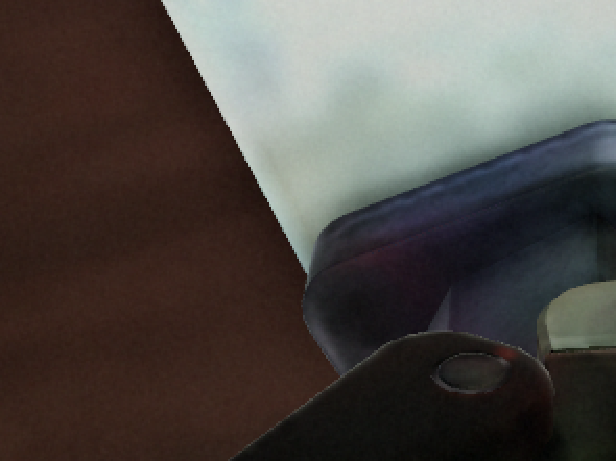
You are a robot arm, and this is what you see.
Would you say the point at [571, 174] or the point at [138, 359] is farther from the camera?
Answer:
the point at [138, 359]
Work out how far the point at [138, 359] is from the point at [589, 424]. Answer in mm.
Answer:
181 mm
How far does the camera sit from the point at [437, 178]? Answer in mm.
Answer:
259 mm
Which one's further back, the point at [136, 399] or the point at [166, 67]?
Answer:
the point at [136, 399]
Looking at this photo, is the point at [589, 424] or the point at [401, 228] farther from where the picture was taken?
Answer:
the point at [401, 228]
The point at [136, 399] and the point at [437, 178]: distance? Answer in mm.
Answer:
77 mm
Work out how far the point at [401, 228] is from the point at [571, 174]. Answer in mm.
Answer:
28 mm
